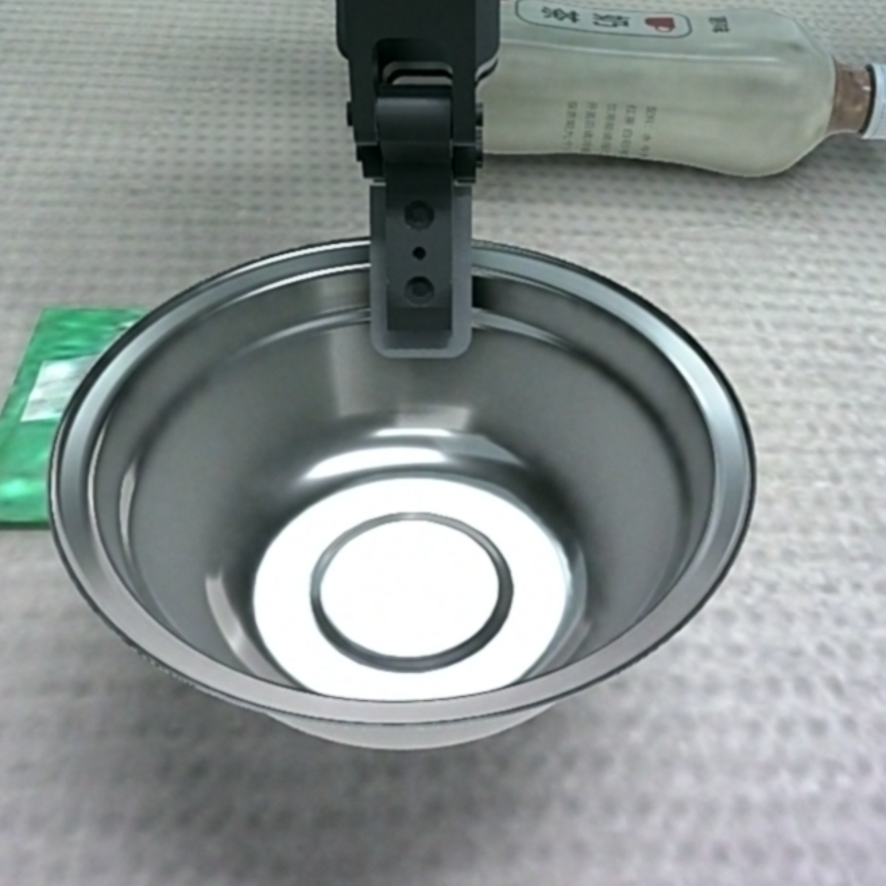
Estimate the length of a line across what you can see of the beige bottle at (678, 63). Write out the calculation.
True size ≈ 6.3 cm
Opposite edges: (669, 161), (683, 10)
Apparent size = √((683 - 669)² + (161 - 10)²) = 152 px
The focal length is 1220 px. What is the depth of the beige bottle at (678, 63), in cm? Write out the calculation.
Distance = focal length × true size / apparent size = 1220 × 6.3 / 152 = 50.6 cm
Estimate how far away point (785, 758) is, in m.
0.288
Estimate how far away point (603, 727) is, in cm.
29.1
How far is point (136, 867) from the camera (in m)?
0.254
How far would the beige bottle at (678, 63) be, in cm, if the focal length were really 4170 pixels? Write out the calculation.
Distance = focal length × true size / apparent size = 4170 × 6.3 / 152 = 172.8 cm
